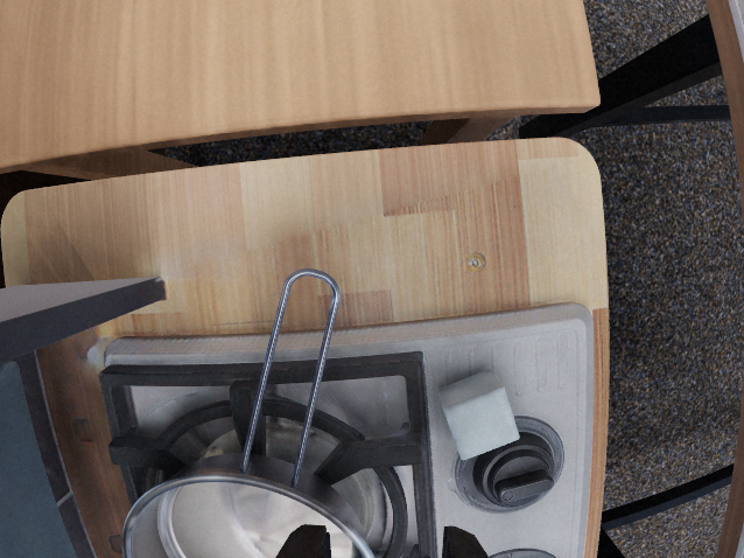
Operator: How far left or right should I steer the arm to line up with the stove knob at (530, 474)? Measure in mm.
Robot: Around 58 mm right.
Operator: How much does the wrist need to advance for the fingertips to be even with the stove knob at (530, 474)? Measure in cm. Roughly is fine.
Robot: The stove knob at (530, 474) is 5 cm ahead.
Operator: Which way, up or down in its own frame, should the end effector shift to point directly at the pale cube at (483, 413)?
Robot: Move up.
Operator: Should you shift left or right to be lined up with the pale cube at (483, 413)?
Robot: It's right for the pale cube at (483, 413).
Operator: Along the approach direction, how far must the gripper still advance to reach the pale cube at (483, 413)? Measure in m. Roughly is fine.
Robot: Approximately 0.04 m.
